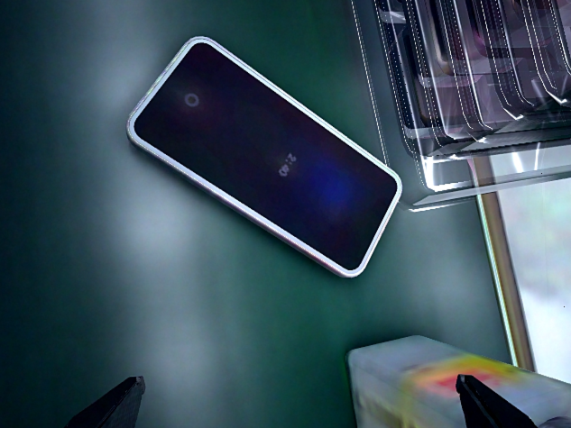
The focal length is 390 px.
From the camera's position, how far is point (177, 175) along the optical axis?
220 millimetres

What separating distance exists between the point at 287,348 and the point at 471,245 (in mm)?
150

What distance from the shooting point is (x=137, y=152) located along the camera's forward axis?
8.48 inches

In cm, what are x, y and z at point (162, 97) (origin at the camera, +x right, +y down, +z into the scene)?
(-6.6, -6.3, 21.2)

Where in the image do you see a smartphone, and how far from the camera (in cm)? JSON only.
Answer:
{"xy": [237, 158], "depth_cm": 22.0}

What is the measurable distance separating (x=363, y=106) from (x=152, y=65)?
0.440 feet

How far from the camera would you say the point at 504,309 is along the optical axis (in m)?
0.27

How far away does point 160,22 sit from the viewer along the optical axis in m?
0.23

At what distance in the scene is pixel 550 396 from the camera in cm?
14.4

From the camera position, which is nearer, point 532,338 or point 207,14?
point 207,14

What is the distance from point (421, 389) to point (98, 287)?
0.533ft

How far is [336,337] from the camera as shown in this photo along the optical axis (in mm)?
235

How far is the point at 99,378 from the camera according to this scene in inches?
7.74

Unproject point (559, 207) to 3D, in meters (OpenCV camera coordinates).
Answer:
(0.213, -0.005, 0.295)

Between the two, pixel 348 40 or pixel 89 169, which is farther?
pixel 348 40

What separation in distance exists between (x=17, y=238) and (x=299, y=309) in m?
0.15

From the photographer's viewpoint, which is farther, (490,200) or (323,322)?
(490,200)

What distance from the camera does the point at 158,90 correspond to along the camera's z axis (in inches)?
8.34
